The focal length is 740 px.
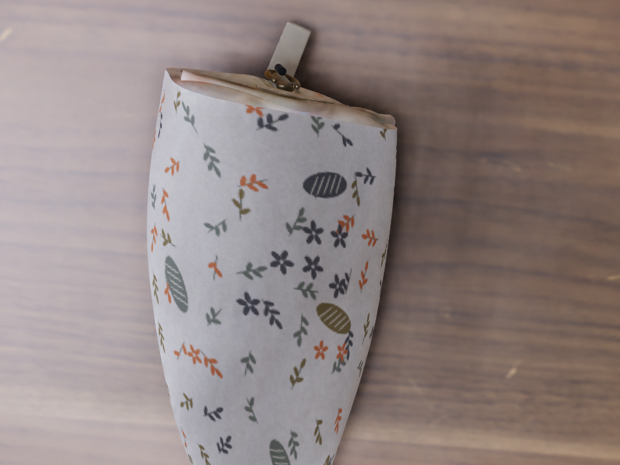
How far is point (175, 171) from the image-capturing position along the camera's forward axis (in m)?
0.175

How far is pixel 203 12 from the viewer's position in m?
0.214

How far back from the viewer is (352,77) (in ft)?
0.722

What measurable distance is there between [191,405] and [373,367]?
2.88 inches

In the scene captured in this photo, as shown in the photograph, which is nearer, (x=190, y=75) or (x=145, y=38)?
(x=190, y=75)

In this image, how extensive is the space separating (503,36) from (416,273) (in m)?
0.077

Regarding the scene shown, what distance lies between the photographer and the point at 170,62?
216 millimetres

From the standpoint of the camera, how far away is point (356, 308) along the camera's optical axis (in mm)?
213

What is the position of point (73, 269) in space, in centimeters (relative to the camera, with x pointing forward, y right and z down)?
(22.7, -7.2, 1.1)

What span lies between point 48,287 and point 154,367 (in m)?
0.041

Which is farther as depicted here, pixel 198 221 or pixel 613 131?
pixel 613 131

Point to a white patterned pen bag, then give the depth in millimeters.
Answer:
(248, 240), 184 millimeters

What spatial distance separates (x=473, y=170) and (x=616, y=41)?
5.7cm

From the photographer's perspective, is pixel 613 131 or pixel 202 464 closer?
pixel 202 464

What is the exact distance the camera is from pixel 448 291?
235 millimetres

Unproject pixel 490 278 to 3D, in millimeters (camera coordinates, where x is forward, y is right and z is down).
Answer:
(235, 57, 15)

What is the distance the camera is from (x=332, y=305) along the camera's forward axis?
0.204 metres

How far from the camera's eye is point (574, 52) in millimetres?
223
